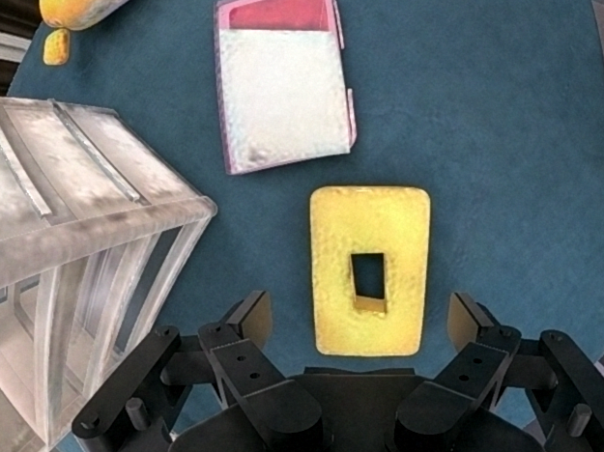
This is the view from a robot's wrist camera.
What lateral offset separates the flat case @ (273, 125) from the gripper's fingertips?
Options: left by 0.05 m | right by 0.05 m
left by 0.05 m
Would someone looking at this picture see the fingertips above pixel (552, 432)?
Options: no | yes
yes
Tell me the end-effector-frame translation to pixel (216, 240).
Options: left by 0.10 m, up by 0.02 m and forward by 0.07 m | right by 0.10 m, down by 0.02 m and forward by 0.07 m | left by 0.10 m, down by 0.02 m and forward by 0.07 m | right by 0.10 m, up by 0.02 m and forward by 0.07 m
left by 0.10 m, up by 0.02 m and forward by 0.07 m
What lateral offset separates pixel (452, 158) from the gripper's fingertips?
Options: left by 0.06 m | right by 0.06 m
right by 0.06 m
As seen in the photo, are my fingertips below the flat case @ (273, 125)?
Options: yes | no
yes
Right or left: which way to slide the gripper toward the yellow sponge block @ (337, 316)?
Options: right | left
left
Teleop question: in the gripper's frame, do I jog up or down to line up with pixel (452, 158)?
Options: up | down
up
